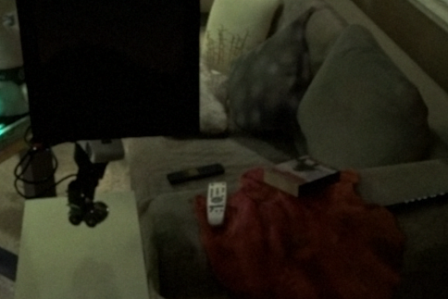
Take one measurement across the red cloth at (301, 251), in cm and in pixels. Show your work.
True span ≈ 47.3 cm
Endpoints: (207, 251), (403, 251)
Apparent span = 403 - 207 = 196 px
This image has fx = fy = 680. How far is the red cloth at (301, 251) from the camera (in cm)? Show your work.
Depth = focal length × true span / apparent span = 680 × 47.3 / 196 = 164.1 cm
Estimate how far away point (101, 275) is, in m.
1.380
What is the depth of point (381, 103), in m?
1.927
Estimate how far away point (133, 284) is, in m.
1.355
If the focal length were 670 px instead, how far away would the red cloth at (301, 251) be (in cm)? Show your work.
Depth = focal length × true span / apparent span = 670 × 47.3 / 196 = 161.7 cm
